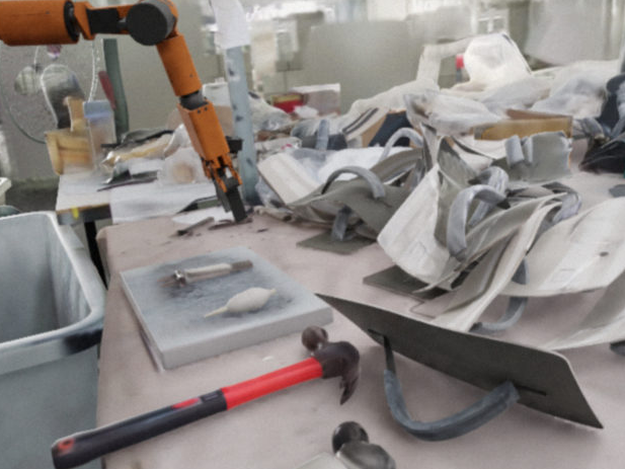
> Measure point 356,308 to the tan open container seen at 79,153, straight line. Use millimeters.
1377
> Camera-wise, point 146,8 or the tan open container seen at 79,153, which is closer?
point 146,8
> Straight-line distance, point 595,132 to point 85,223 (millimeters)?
1543
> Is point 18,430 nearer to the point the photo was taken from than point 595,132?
yes
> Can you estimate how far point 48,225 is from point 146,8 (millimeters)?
1138
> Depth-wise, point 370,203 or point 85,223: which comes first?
point 370,203
